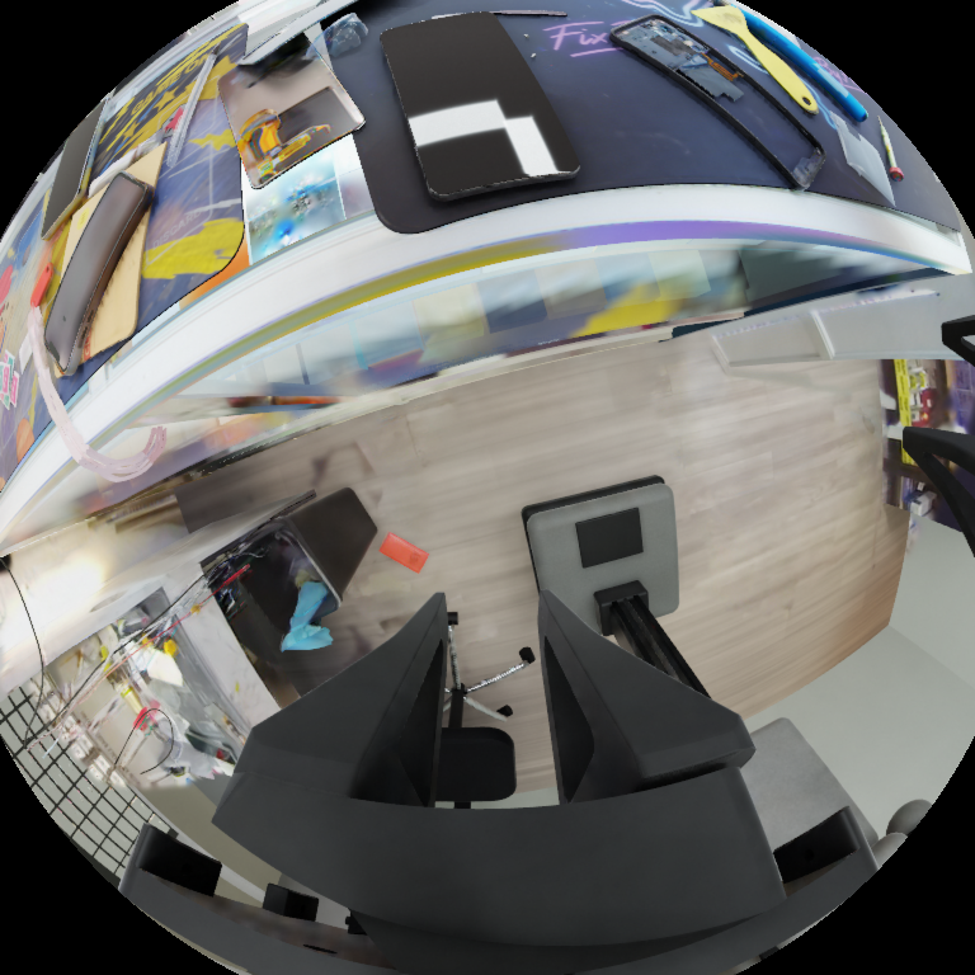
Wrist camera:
The alignment correction needed for the point at 464,128 in the end effector's frame is 1.2 cm to the left and 18.8 cm up.
The Euclidean distance from the gripper fingertips to the tan flat packet at 123,296 is 28.8 cm.
Aiming the tool tip at the black screen panel without moving forward requires 0.0 cm to the left and 20.9 cm up.
In the photo, the point at 316,141 is found to the left of the gripper.
Relative to where the jaws point in the wrist view, the point at 316,141 is 19.8 cm up.
